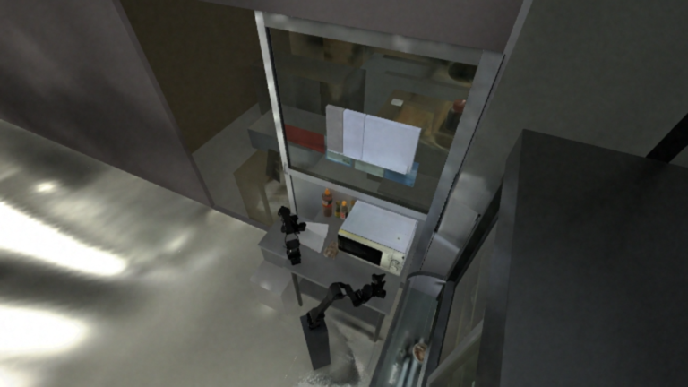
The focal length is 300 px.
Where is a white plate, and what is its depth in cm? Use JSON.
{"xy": [306, 236], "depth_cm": 216.1}
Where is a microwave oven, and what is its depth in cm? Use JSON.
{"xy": [384, 231], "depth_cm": 197.9}
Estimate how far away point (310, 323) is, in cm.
174.4
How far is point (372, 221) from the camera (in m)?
2.04
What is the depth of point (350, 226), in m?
2.01
